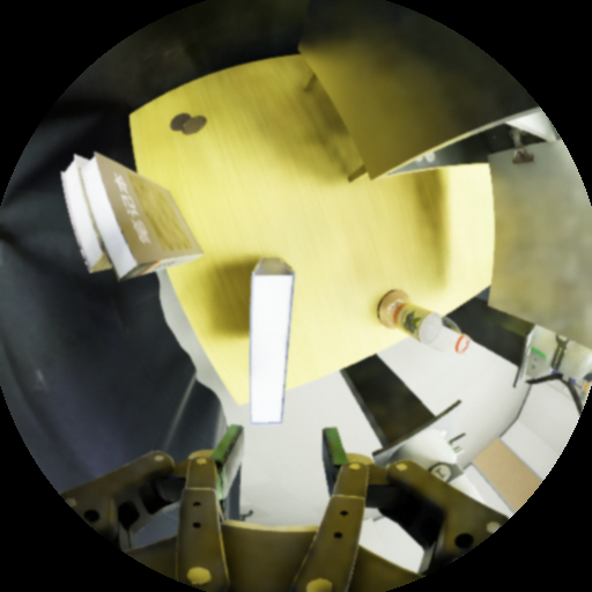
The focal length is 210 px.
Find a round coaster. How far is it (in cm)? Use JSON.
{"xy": [396, 293], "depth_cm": 45.0}
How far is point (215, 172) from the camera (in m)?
0.353
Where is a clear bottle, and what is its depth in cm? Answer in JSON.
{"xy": [444, 340], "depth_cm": 27.9}
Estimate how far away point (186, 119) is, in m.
0.308
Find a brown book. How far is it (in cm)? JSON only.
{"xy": [137, 204], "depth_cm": 19.5}
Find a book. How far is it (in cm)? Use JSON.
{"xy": [279, 282], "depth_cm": 17.8}
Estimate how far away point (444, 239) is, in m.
0.449
